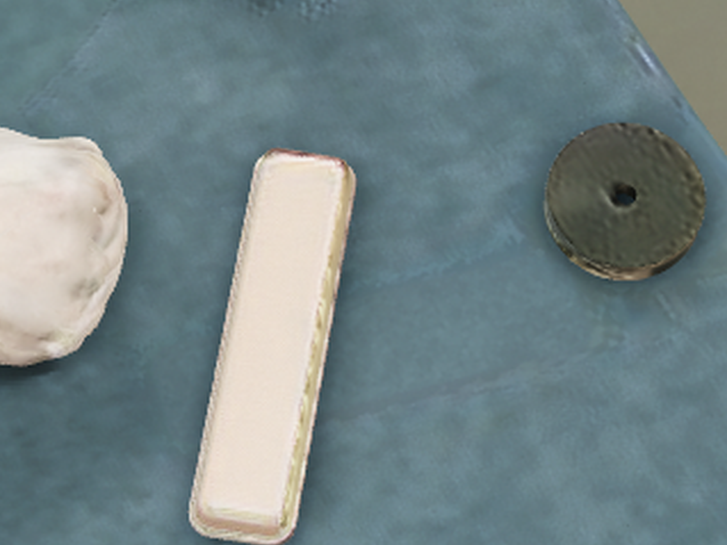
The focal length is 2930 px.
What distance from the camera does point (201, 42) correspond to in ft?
4.997

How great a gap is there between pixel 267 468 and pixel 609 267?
0.204m

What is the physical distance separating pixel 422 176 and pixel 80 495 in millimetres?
241

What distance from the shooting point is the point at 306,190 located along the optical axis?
1.466 meters

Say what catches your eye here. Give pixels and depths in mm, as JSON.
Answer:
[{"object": "dark round disc", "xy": [643, 165], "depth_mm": 1489}, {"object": "long case", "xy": [304, 190], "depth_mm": 1466}]

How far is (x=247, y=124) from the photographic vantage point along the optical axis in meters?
1.507

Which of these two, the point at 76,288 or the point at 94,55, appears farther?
the point at 94,55

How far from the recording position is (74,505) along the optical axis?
142.5 cm

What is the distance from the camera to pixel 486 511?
1.433 m

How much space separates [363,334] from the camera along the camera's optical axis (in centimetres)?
146.5

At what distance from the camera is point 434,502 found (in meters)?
1.433

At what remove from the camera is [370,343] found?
146.4 centimetres

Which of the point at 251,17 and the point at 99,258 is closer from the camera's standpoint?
the point at 99,258

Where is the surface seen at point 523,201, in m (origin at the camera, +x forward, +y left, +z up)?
(1.497, -0.082, 0.036)

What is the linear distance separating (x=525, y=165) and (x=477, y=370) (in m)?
0.116

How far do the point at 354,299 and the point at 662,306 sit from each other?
0.156 m

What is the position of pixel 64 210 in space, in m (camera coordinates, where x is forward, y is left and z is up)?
(1.395, 0.141, 0.029)
